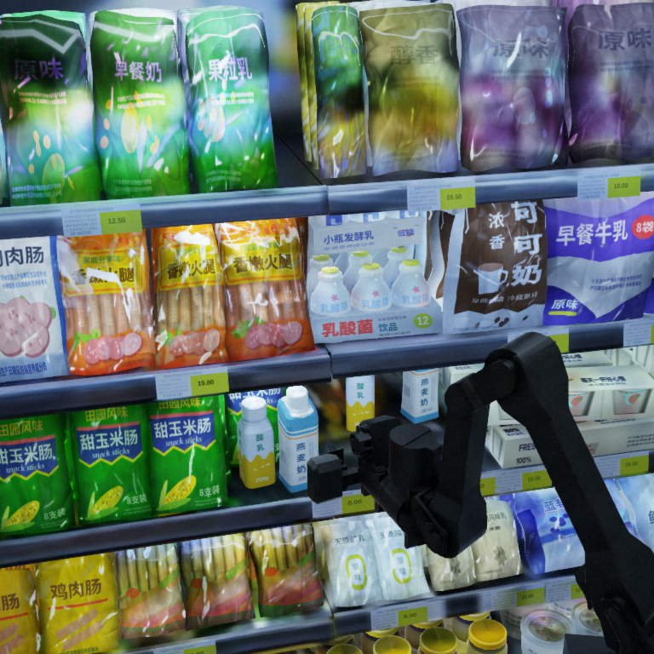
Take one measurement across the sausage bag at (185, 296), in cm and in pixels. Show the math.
True size ≈ 9.3 cm
Edge pixels: (154, 298), (224, 294)
Size in pixels = √((224 − 154)² + (298 − 294)²) = 70 px
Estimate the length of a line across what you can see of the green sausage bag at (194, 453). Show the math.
True size ≈ 10.5 cm
Edge pixels: (149, 458), (223, 451)
Size in pixels = √((223 − 149)² + (458 − 451)²) = 74 px
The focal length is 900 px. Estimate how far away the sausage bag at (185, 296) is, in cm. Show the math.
Depth = focal length × true size / size in pixels = 900 × 9.3 / 70 = 119.6 cm
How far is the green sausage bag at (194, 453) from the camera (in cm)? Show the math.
Depth = focal length × true size / size in pixels = 900 × 10.5 / 74 = 127.7 cm
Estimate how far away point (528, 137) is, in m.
1.209
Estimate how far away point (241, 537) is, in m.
1.424
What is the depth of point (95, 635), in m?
1.331
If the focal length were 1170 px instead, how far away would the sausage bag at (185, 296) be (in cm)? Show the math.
Depth = focal length × true size / size in pixels = 1170 × 9.3 / 70 = 155.4 cm
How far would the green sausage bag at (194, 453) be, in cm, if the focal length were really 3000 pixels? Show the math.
Depth = focal length × true size / size in pixels = 3000 × 10.5 / 74 = 425.7 cm
